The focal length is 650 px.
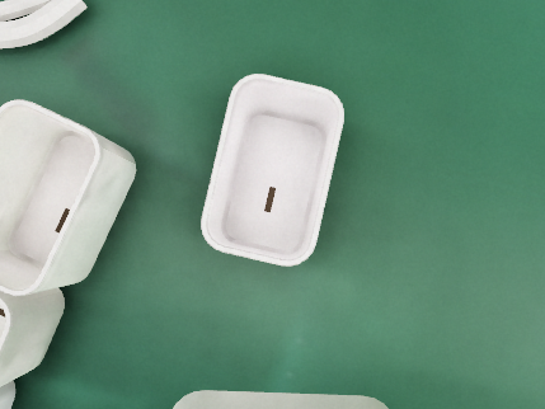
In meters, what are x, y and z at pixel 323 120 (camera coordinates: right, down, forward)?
(0.015, -0.025, 0.191)

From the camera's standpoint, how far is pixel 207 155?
0.669 ft

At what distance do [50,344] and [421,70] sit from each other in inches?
5.68

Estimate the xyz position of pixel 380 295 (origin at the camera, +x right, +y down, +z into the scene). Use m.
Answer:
(0.034, 0.028, 0.201)

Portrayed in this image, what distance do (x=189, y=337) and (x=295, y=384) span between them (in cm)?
3.6

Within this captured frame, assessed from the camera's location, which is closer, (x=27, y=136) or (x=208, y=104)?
(x=27, y=136)

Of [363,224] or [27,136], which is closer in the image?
[27,136]

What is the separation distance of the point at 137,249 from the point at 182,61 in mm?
61

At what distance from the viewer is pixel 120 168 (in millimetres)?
181

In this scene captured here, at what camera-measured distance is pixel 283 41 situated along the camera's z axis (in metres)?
0.206

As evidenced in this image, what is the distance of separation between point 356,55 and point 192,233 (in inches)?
2.99

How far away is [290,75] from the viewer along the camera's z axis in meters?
0.205

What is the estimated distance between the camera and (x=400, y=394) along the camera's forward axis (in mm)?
200

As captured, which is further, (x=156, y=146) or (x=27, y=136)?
(x=156, y=146)

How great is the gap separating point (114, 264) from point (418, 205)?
0.317 feet

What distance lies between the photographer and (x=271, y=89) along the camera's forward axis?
0.171 meters

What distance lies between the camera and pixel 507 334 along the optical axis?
200 mm

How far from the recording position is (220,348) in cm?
20.1

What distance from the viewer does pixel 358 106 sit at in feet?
0.670

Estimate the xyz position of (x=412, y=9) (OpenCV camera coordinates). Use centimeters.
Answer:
(4.4, -6.2, 20.6)
